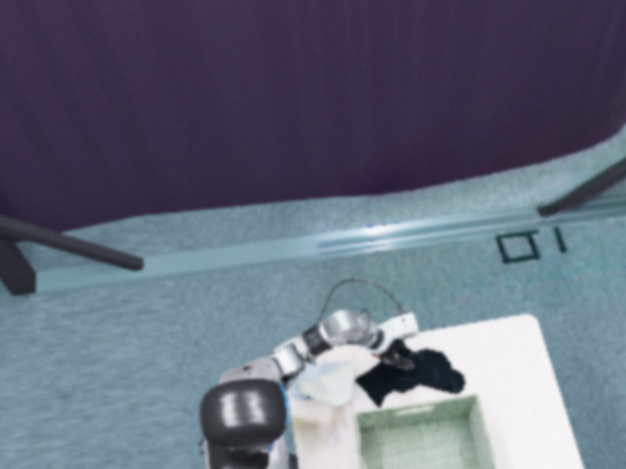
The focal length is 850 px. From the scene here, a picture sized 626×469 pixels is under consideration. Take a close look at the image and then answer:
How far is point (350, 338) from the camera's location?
68.27 inches

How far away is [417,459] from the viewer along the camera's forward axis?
5.810 ft

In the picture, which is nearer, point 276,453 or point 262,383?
point 262,383

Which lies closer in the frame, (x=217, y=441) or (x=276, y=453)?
(x=217, y=441)

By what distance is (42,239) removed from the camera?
272.7 cm

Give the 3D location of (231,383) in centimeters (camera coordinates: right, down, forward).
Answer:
(-12.7, 23.6, 132.5)

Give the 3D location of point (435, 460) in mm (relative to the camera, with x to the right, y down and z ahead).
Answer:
(263, 485, 1766)

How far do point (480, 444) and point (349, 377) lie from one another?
12.84 inches

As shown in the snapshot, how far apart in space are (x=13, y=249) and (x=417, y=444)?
5.249ft

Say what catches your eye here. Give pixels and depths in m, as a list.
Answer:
- black sock [426,365]: 1.870 m
- pale olive-grey sock [334,395]: 1.858 m

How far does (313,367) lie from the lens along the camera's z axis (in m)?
1.901

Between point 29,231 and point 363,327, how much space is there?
4.554ft

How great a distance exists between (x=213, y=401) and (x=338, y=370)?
0.611 m

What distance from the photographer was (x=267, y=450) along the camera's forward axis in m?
1.338

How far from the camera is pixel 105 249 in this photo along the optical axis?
9.404 feet

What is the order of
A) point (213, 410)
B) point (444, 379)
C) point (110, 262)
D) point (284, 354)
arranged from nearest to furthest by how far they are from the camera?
point (213, 410) → point (284, 354) → point (444, 379) → point (110, 262)

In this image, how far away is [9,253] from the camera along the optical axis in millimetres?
2745

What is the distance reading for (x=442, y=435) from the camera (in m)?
1.796
